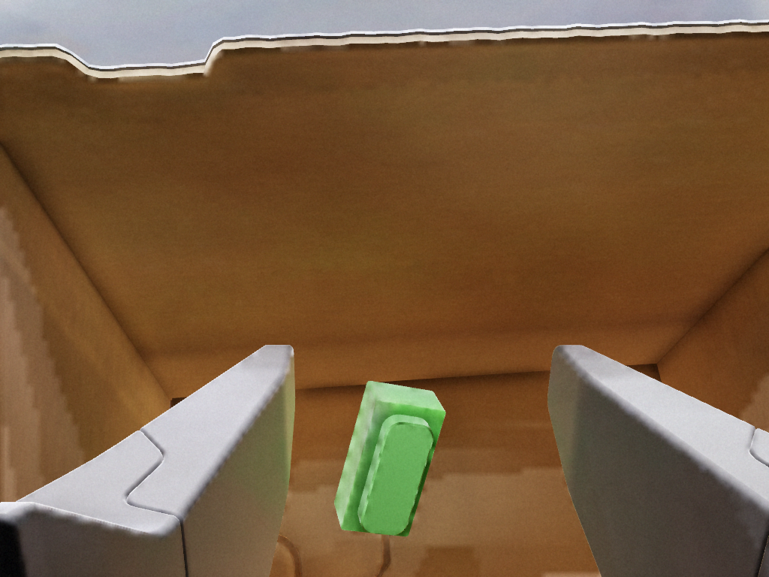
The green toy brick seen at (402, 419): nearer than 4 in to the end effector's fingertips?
Yes
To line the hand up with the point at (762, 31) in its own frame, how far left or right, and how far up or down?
Shift 6.2 cm right and 4.7 cm up.
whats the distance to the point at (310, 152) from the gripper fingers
6.0 cm in a straight line.
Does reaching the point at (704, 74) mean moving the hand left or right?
I'm going with right.
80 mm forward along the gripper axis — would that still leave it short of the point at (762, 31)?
No
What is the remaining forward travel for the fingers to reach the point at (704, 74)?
I'd say 4.4 cm.
